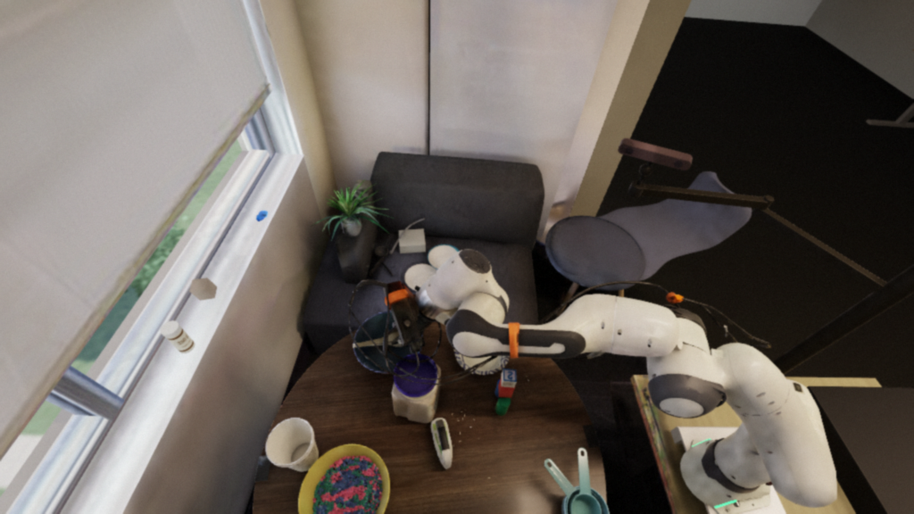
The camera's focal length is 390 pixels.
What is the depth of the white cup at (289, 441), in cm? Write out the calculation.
Physical size: about 10.4 cm
Edges: (267, 437), (317, 448)
Size in pixels = sqrt((317 - 267)^2 + (448 - 437)^2) = 51 px
Distance from the camera = focal length * physical size / size in pixels = 390 * 10.4 / 51 = 79.5 cm
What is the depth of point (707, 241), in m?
2.08
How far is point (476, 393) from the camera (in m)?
0.98
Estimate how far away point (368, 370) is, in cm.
100.4
